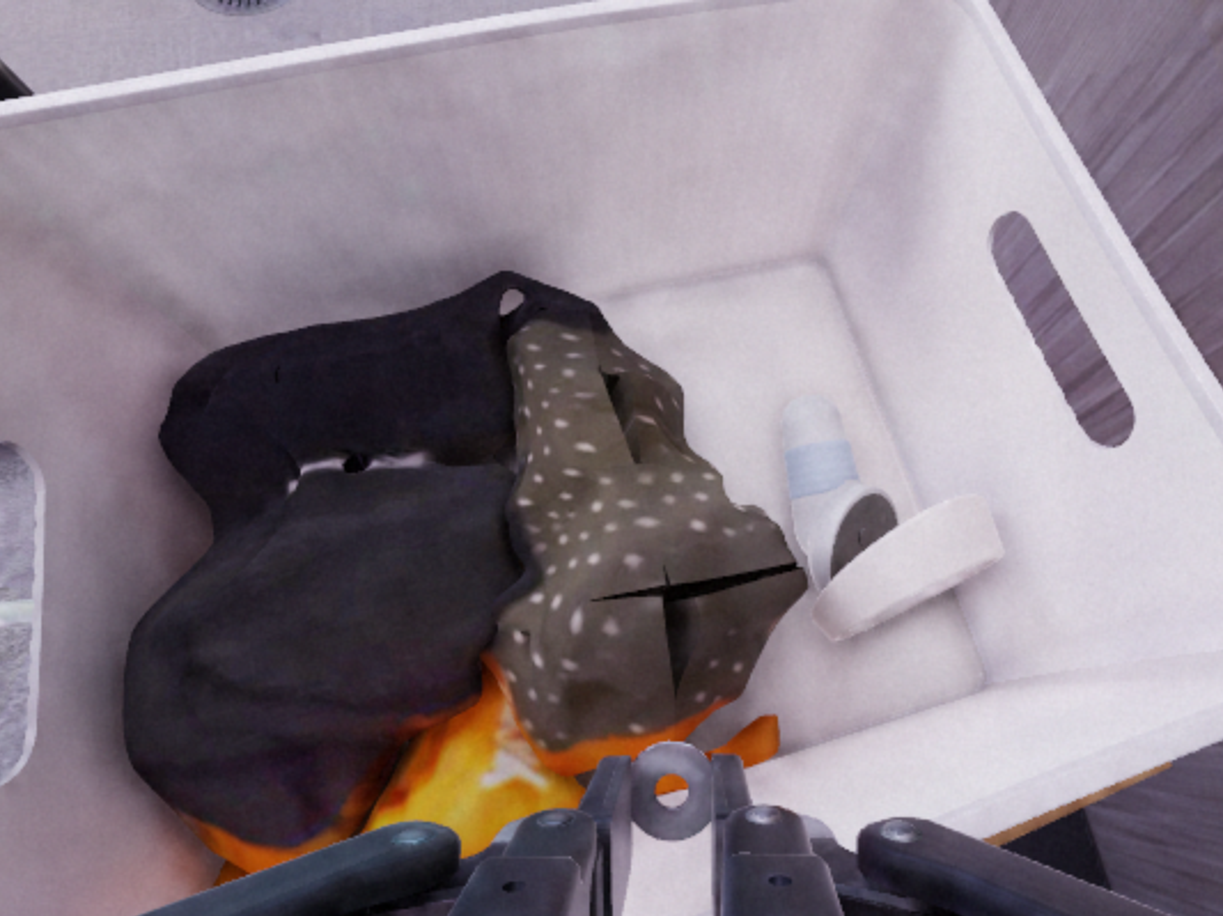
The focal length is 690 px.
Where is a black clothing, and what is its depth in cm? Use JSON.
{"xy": [285, 666], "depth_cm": 23.8}
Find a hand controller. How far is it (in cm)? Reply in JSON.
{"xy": [838, 522], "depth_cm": 31.9}
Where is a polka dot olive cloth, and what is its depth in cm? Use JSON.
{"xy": [632, 501], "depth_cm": 25.9}
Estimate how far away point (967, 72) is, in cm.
28.6
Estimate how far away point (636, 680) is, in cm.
25.4
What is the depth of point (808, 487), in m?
0.34
